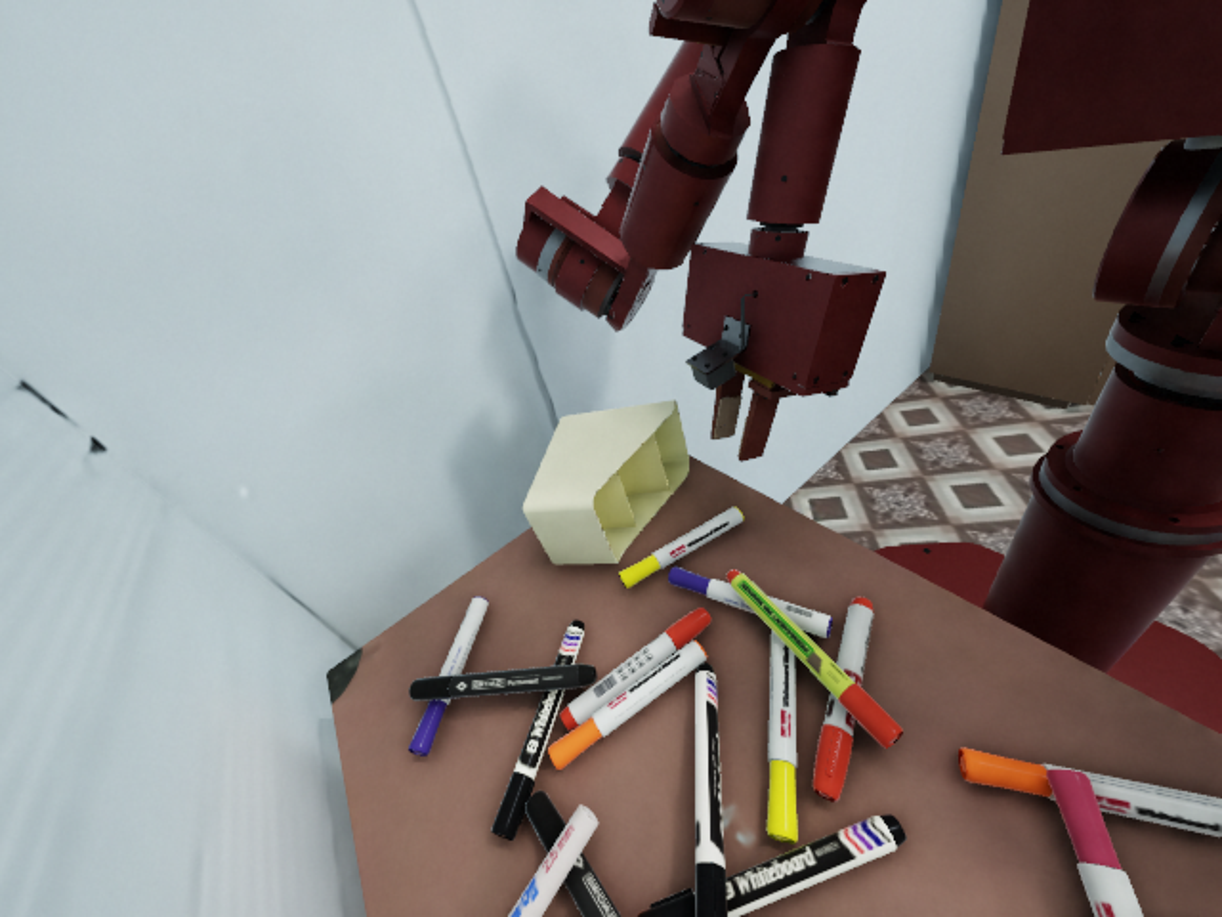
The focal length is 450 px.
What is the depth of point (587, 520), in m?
0.39
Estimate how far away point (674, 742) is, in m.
0.30
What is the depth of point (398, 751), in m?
0.35
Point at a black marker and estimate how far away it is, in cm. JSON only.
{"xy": [545, 715], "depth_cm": 32.6}
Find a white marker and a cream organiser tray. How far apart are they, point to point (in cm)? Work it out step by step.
White marker: at (665, 554), depth ~ 40.8 cm
Cream organiser tray: at (602, 455), depth ~ 42.5 cm
Offset in the image plane ~ 10.8 cm
Depth offset = 42.5 - 40.8 = 1.7 cm
Total distance = sqrt(offset in the image plane**2 + depth offset**2) = sqrt(10.8**2 + 1.7**2) = 10.9 cm
